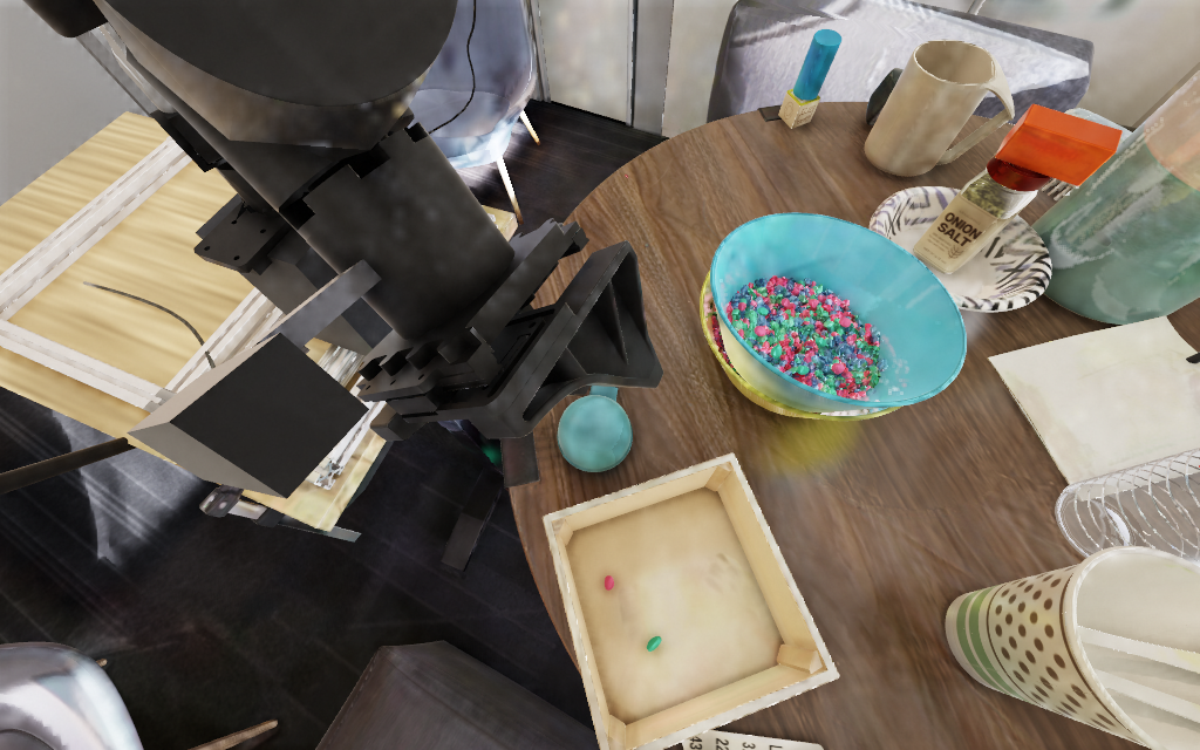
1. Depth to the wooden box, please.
0.305 meters.
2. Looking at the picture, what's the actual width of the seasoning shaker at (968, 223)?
0.051 meters.
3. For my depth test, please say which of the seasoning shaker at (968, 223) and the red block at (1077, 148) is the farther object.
The seasoning shaker.
